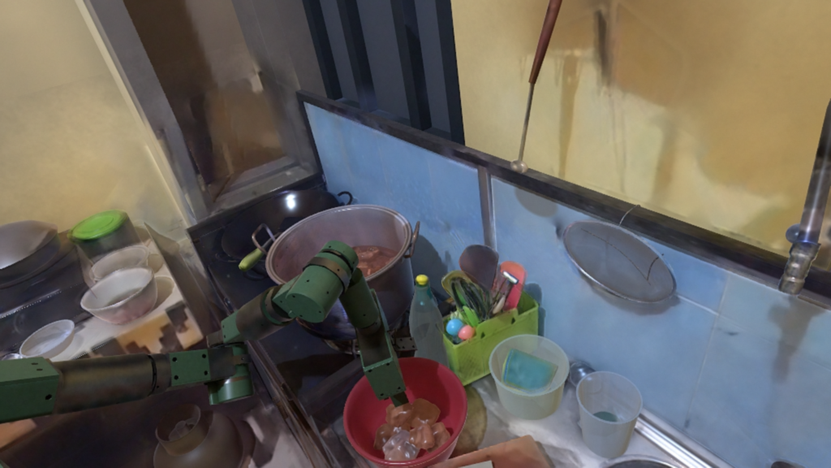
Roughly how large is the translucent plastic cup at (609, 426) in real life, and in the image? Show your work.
Actual size ~ 13.0 cm
Edges: (609, 371), (609, 458)
Size in pixels = 458 - 371 = 87 px
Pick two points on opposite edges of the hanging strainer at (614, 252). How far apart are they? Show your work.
Actual size ~ 12.7 cm
Edges: (598, 220), (640, 302)
Size in pixels = sqrt((640 - 598)**2 + (302 - 220)**2) = 92 px
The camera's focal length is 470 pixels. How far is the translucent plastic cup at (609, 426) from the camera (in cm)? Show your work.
Depth = focal length * actual size / size in pixels = 470 * 13.0 / 87 = 70.2 cm
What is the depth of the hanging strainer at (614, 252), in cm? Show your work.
Depth = focal length * actual size / size in pixels = 470 * 12.7 / 92 = 64.9 cm
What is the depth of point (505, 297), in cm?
81.5
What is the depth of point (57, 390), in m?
0.57
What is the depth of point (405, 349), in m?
0.72
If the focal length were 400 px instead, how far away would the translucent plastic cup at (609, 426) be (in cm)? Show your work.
Depth = focal length * actual size / size in pixels = 400 * 13.0 / 87 = 59.8 cm
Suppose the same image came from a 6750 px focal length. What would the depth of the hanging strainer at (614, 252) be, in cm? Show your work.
Depth = focal length * actual size / size in pixels = 6750 * 12.7 / 92 = 931.8 cm
